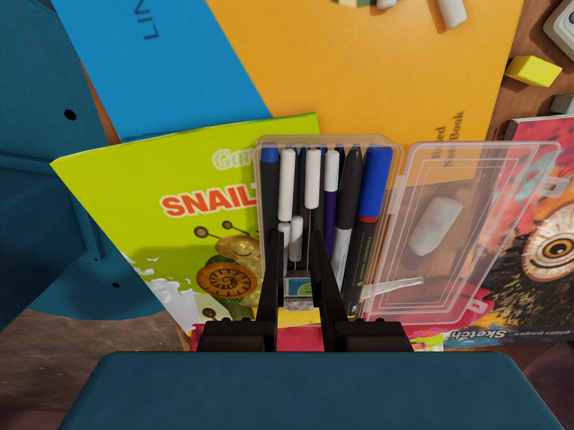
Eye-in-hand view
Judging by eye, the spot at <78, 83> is 28.6 cm from the camera.
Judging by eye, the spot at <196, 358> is 8.0 cm from the camera.
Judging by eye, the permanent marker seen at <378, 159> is 13.6 cm from the camera.
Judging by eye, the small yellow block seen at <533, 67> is 13.7 cm from the camera.
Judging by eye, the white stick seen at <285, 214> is 15.5 cm from the camera.
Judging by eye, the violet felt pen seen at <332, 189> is 15.2 cm from the camera.
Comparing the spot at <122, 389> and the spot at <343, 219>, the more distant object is the spot at <343, 219>.
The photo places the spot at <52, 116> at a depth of 30.6 cm.
